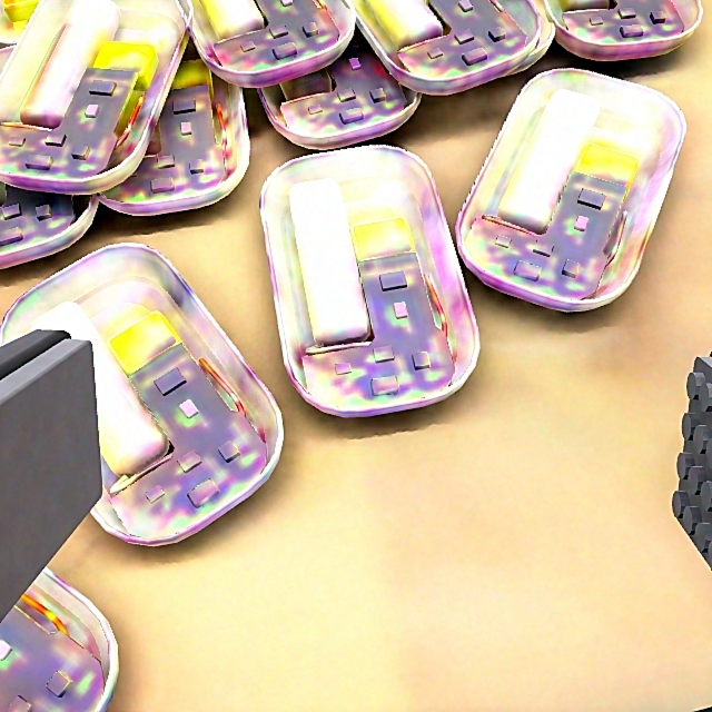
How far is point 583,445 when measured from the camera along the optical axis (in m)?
0.218

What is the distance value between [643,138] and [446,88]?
0.214 feet

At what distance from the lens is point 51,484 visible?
0.089 m

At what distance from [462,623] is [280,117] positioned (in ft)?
0.543

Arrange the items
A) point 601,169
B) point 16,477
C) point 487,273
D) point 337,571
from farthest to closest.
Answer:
point 601,169 > point 487,273 > point 337,571 > point 16,477

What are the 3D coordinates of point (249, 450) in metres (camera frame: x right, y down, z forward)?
(-0.026, 0.023, 0.207)

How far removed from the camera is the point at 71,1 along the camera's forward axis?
0.918 ft

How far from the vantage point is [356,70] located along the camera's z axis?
0.272 m

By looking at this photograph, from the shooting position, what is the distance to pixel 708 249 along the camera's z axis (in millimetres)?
247

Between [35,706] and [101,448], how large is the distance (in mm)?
61

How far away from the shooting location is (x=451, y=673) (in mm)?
192

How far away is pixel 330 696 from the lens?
7.50 inches

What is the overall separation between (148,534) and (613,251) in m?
0.144

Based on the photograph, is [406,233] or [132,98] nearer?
[406,233]

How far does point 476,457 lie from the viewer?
218 mm

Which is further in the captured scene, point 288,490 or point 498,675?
point 288,490

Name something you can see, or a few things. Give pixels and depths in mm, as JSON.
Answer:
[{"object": "casing", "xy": [559, 139], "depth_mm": 254}]

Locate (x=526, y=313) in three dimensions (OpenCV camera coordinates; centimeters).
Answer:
(4.8, -1.2, 23.9)
